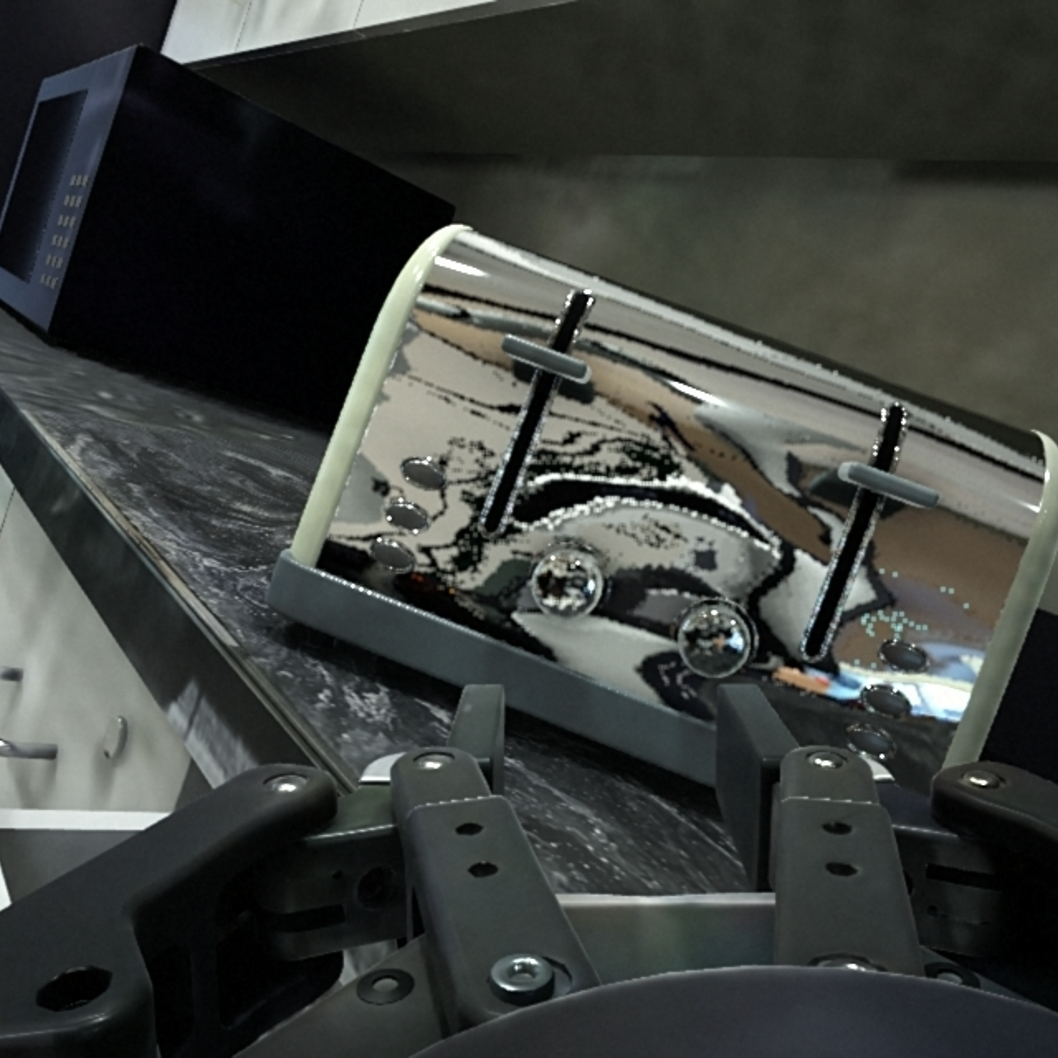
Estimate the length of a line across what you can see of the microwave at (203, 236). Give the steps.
Physical size ≈ 33.4 cm
Opposite edges: (138, 363), (269, 110)
Apparent size = sqrt((269 - 138)^2 + (363 - 110)^2) = 285 px
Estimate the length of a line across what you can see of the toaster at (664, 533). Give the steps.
Physical size ≈ 25.5 cm
Opposite edges: (339, 417), (1016, 660)
Apparent size = sqrt((1016 - 339)^2 + (660 - 417)^2) = 719 px
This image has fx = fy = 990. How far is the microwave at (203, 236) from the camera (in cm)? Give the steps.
Distance from the camera = focal length * physical size / apparent size = 990 * 33.4 / 285 = 116.0 cm
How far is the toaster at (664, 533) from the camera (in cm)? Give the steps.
Distance from the camera = focal length * physical size / apparent size = 990 * 25.5 / 719 = 35.1 cm
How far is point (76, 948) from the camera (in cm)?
9.0
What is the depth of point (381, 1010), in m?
0.09
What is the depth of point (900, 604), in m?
0.35
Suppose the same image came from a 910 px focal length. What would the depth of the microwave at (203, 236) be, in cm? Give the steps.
Distance from the camera = focal length * physical size / apparent size = 910 * 33.4 / 285 = 106.6 cm
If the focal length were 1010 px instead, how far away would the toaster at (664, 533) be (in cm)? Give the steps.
Distance from the camera = focal length * physical size / apparent size = 1010 * 25.5 / 719 = 35.8 cm
